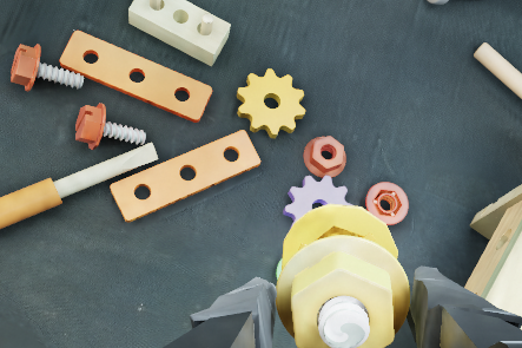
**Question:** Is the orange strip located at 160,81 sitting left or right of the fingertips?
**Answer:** left

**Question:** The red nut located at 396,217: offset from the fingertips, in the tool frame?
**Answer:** right by 50 millimetres, then down by 113 millimetres, then forward by 354 millimetres

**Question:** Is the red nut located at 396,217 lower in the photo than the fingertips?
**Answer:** no

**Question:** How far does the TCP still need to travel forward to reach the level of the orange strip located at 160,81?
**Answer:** about 382 millimetres

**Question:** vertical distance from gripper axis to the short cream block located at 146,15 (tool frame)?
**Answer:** up by 33 millimetres

